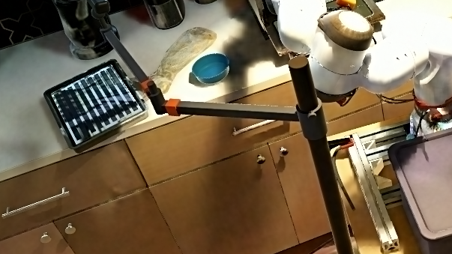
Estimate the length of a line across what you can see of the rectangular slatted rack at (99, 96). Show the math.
Real size ≈ 20.3 cm
Edge pixels: (63, 120), (127, 88)
Size in the image = sqrt((127 - 63)^2 + (120 - 88)^2) = 72 px
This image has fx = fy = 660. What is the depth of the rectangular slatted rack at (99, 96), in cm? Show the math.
Distance from the camera = focal length * real size / size in the image = 660 * 20.3 / 72 = 186.1 cm
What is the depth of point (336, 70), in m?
1.374
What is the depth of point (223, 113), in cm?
132.8
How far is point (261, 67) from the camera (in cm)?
202.6
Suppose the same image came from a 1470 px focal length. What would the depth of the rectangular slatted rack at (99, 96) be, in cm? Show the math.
Distance from the camera = focal length * real size / size in the image = 1470 * 20.3 / 72 = 414.5 cm
